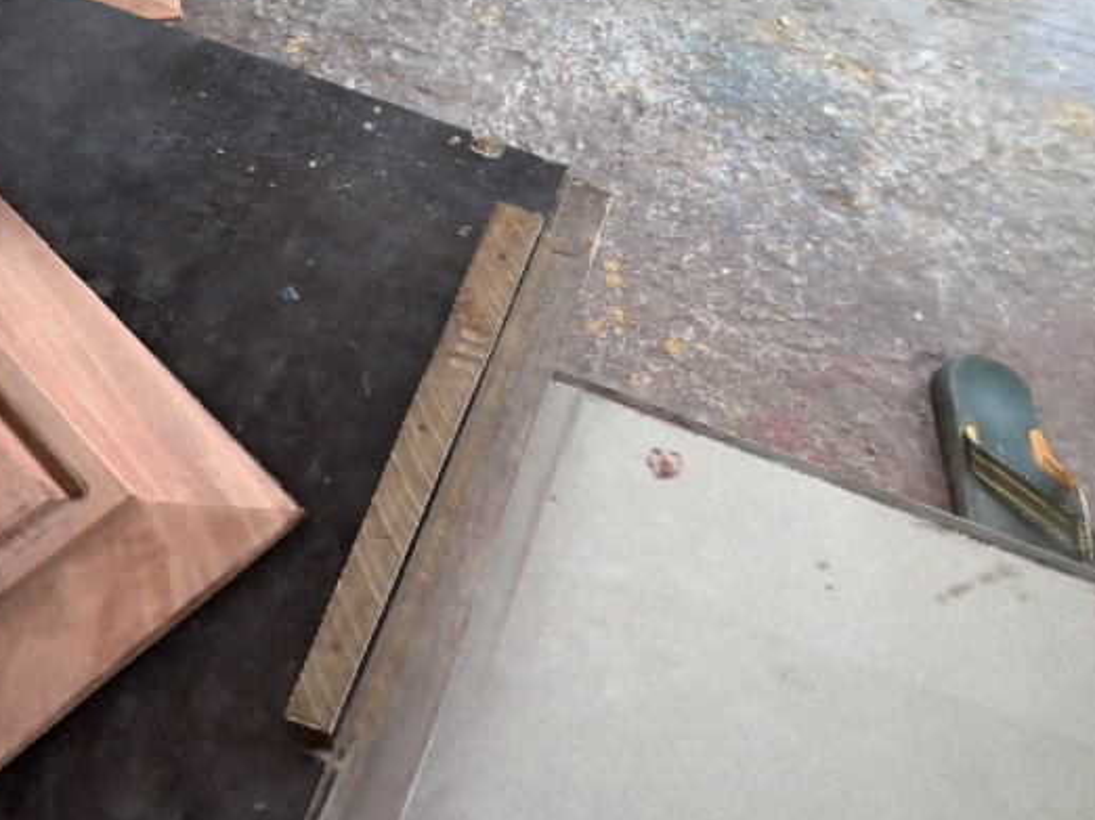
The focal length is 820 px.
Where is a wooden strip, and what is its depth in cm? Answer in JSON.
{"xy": [439, 403], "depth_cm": 34.1}
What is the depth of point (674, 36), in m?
0.88
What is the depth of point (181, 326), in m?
0.35
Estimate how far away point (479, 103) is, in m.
0.79
